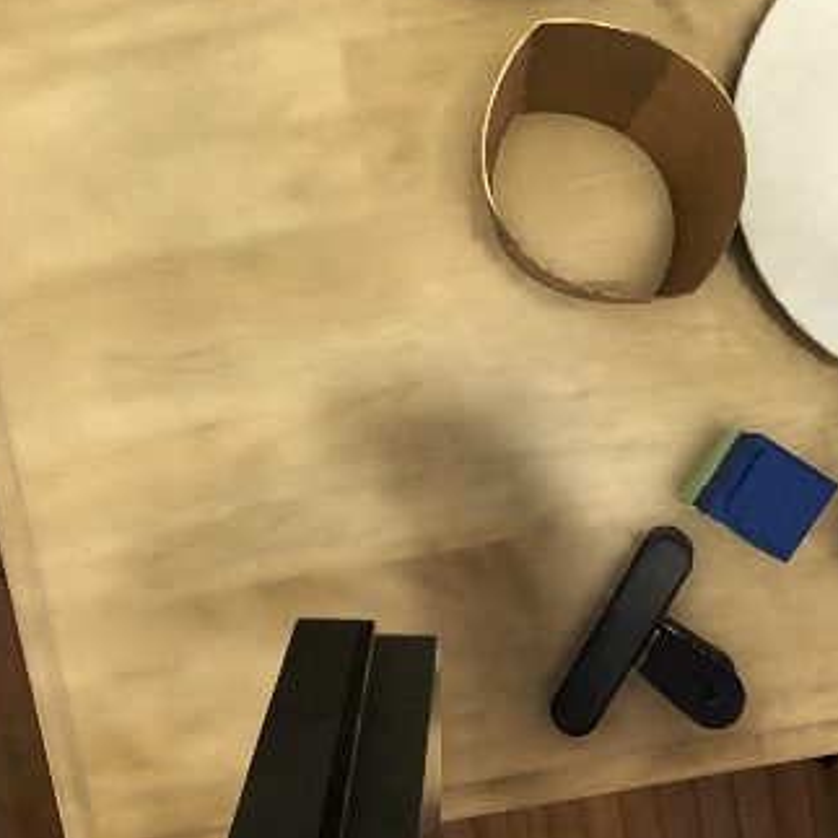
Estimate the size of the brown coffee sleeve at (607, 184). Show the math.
Real span ~ 7.9 cm
Edges: (579, 298), (645, 34)
Span in pixels = sqrt((645 - 579)**2 + (298 - 34)**2) = 272 px
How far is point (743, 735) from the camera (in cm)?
32.1
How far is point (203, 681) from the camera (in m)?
0.321
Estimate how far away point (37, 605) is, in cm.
32.0
